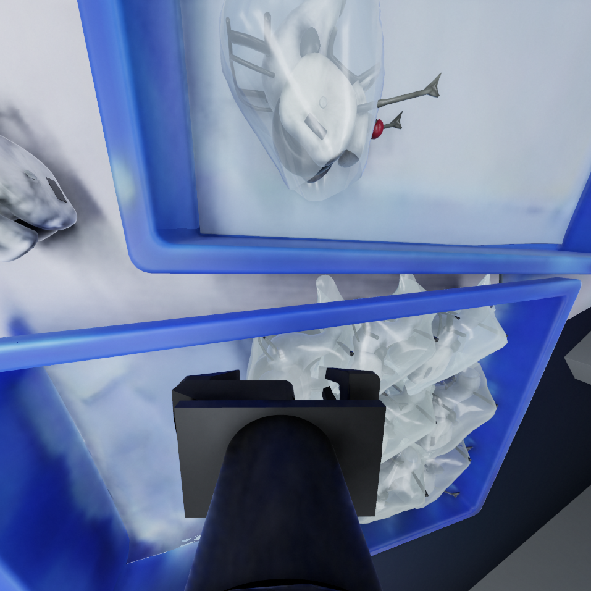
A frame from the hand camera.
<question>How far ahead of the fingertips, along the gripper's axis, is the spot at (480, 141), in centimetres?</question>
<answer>5.6 centimetres forward.</answer>
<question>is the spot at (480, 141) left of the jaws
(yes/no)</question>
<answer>No</answer>
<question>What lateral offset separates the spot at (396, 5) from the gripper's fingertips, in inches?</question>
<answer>Looks like 3.8 inches right.</answer>
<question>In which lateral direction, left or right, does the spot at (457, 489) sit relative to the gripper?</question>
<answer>I'm going with right.</answer>
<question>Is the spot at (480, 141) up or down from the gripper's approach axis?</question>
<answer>The gripper should go up.</answer>
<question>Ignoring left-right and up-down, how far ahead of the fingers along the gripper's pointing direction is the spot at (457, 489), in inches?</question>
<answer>Around 3.6 inches to go.</answer>
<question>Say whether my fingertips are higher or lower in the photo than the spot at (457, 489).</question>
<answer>The fingertips are higher in the photo.</answer>
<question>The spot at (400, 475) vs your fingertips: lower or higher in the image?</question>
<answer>In the image, the spot at (400, 475) appears lower than the fingertips.</answer>
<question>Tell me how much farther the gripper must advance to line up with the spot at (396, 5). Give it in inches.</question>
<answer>The spot at (396, 5) is 0.6 inches ahead.</answer>
